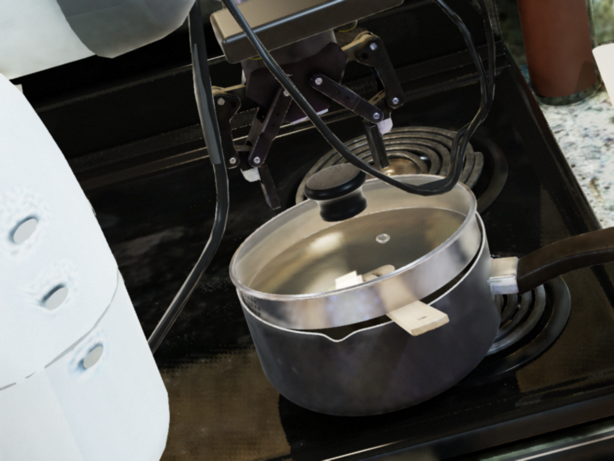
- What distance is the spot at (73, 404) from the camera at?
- 54.8 cm
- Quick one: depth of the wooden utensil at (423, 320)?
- 99.3 cm
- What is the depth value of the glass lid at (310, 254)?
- 109.3 cm
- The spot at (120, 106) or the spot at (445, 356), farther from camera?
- the spot at (120, 106)
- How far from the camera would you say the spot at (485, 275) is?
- 111.6 cm
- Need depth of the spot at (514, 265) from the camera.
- 112.8 cm
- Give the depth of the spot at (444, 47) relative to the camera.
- 158.6 cm
